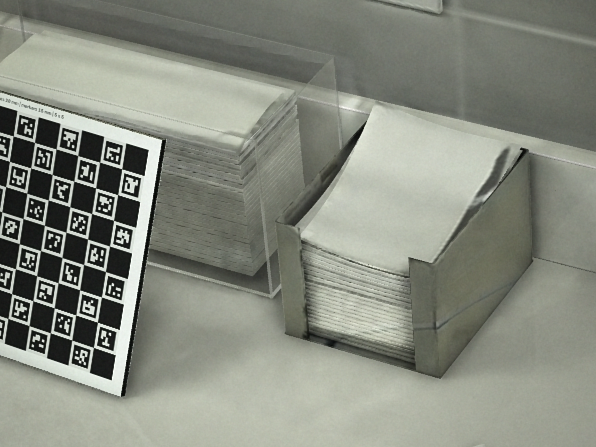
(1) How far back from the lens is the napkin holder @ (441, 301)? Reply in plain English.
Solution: 2.21 m.
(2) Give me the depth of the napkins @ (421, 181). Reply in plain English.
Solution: Its depth is about 2.28 m.
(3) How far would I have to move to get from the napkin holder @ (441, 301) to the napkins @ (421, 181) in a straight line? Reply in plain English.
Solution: Around 0.12 m, point to point.
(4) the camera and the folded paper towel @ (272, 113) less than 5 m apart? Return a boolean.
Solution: true
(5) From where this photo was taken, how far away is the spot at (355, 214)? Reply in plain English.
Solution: 2.27 m from the camera.
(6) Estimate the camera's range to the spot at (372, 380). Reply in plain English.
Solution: Maybe 2.25 m.
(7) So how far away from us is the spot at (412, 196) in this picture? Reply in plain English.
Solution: I'd estimate 2.28 m.
